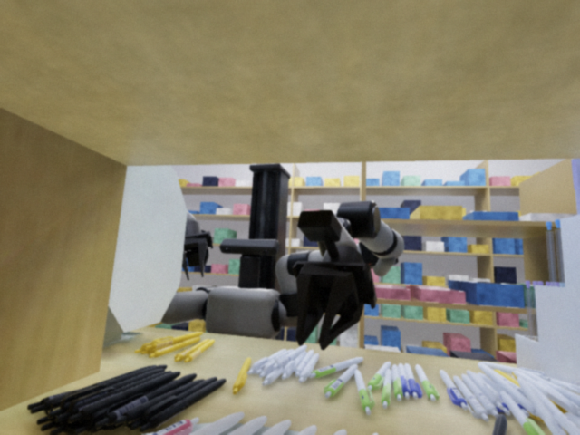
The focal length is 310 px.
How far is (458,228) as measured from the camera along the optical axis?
1505 millimetres

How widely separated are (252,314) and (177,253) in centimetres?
27.7

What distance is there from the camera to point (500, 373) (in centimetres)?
46.7

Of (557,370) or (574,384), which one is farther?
(557,370)

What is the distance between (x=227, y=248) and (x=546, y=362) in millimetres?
734

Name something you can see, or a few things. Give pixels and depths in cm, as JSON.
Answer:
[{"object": "black pen", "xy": [138, 401], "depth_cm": 32.0}, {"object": "white green pen", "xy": [365, 401], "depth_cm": 36.5}]

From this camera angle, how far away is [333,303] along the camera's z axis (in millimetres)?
355

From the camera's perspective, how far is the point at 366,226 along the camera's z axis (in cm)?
49.9

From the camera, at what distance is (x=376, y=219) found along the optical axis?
1.695ft

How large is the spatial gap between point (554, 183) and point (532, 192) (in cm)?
18.7

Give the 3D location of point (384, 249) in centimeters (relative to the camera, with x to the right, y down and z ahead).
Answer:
(19.0, 6.5, 63.2)

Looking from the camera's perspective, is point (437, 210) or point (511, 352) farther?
point (511, 352)

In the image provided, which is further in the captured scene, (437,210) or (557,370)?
(437,210)

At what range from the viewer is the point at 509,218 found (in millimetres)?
1376

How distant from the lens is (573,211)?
135.8cm

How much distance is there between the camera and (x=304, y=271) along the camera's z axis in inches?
15.83

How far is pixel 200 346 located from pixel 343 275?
0.339 meters

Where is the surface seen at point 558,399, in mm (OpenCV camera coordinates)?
(300, 203, 352)
